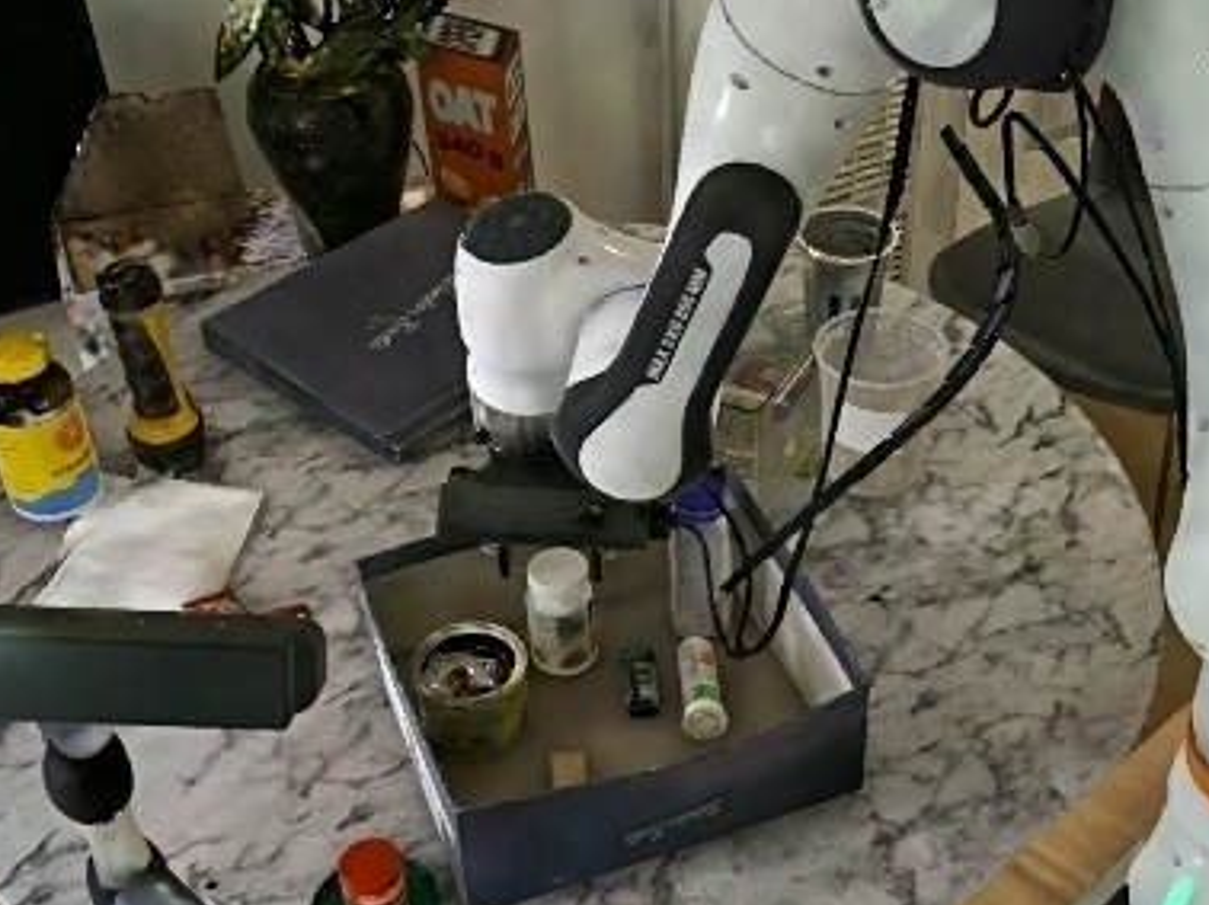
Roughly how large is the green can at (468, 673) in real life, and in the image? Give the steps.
Physical size ≈ 10.1 cm
Endpoints: (465, 624), (474, 754)
Size in pixels = √((474 − 465)² + (754 − 624)²) = 130 px
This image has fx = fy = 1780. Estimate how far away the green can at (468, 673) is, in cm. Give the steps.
Depth = focal length × physical size ÷ size in pixels = 1780 × 10.1 ÷ 130 = 138.3 cm
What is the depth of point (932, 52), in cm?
80.5
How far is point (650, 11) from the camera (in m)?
2.522
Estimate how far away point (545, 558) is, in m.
1.385
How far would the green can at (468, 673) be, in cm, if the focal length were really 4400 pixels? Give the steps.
Depth = focal length × physical size ÷ size in pixels = 4400 × 10.1 ÷ 130 = 341.8 cm
